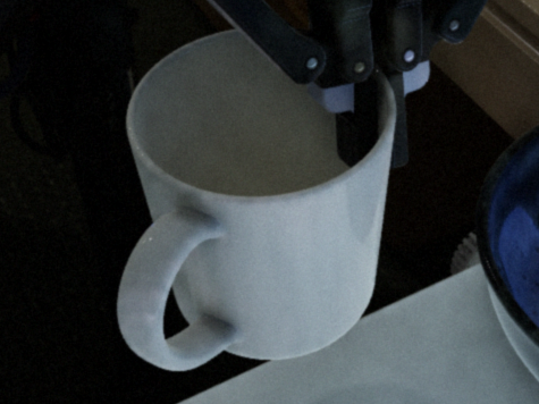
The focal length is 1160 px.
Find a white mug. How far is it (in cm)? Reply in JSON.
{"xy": [250, 146], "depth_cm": 46.1}
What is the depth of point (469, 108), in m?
1.38
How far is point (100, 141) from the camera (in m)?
1.11
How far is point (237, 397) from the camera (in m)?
0.49
